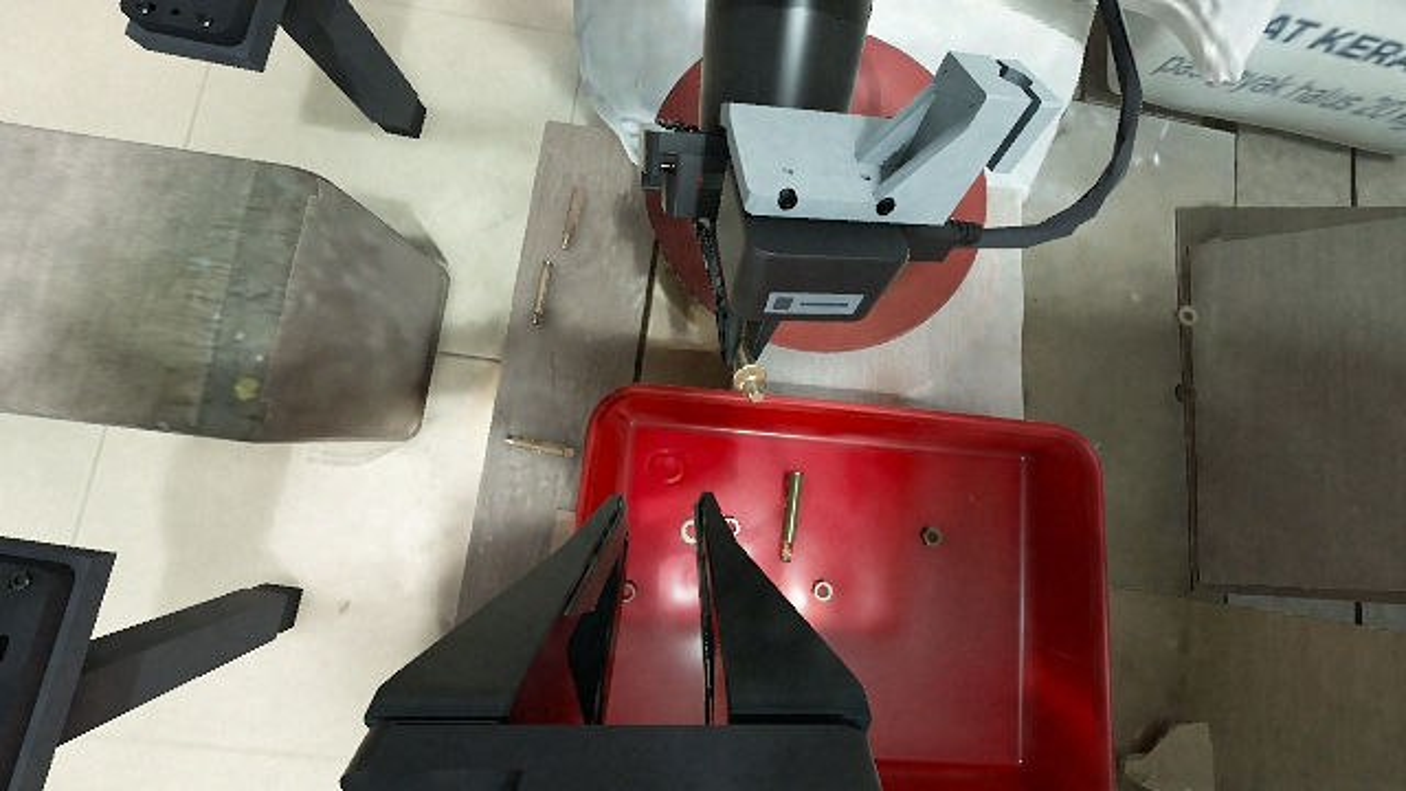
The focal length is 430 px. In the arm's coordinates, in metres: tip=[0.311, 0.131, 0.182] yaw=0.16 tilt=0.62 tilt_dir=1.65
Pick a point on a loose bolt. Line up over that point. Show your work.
Loose bolt: pixel (789, 541)
Spot straight below the gripper: (671, 475)
Gap right in the image ≈ 0.078 m
Gap up in the image ≈ -0.042 m
Image right, in the arm's axes = (cos(yaw), sin(yaw)) = (cos(0.16), sin(0.16)) = (0.987, 0.159)
Image up, in the arm's axes = (-sin(yaw), cos(yaw)) = (-0.159, 0.987)
Move = gap right * image right + gap up * image up = 0.078 * (0.987, 0.159) + (-0.042) * (-0.159, 0.987) = (0.084, -0.029) m
New position = tip + move = (0.311, 0.131) + (0.084, -0.029) = (0.395, 0.102) m
Length of the move = sqrt(0.084^2 + (-0.029)^2) = 0.089 m
Lined up before moving (within 0.02 m)? 0.089 >= 0.02, so no
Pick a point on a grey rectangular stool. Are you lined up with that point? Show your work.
Grey rectangular stool: pixel (266, 266)
Spot straight below the gripper: (671, 475)
Gap right in the image ≈ -0.276 m
Gap up in the image ≈ 0.141 m
Image right, in the arm's axes = (cos(yaw), sin(yaw)) = (cos(0.16), sin(0.16)) = (0.987, 0.159)
Image up, in the arm's axes = (-sin(yaw), cos(yaw)) = (-0.159, 0.987)
Move = gap right * image right + gap up * image up = -0.276 * (0.987, 0.159) + 0.141 * (-0.159, 0.987) = (-0.295, 0.095) m
New position = tip + move = (0.311, 0.131) + (-0.295, 0.095) = (0.016, 0.226) m
Length of the move = sqrt((-0.295)^2 + 0.095^2) = 0.310 m
Lined up (within 0.02 m)? 0.310 >= 0.02, so no
